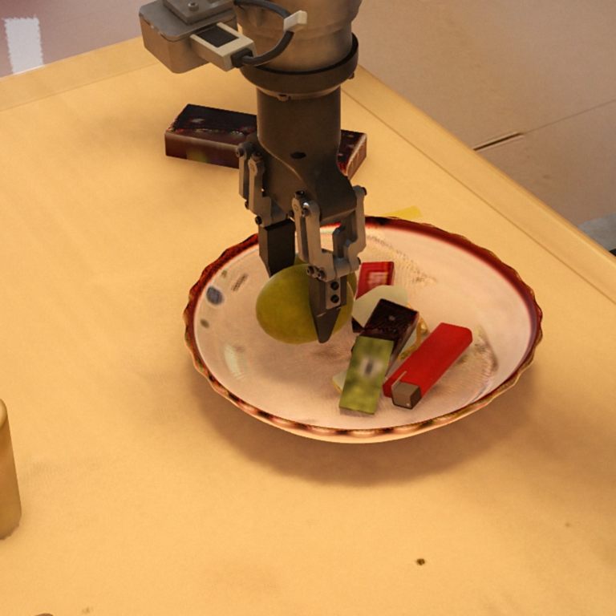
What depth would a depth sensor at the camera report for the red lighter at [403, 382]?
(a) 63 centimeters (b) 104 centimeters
b
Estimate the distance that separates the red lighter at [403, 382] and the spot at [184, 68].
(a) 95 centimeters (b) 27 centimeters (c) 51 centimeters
b
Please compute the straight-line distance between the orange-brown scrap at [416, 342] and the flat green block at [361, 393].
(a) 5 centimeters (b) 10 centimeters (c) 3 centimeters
a
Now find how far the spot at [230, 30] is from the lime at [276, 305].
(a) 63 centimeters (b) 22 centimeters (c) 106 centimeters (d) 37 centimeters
b
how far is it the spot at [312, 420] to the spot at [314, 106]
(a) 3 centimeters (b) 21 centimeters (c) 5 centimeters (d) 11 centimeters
b
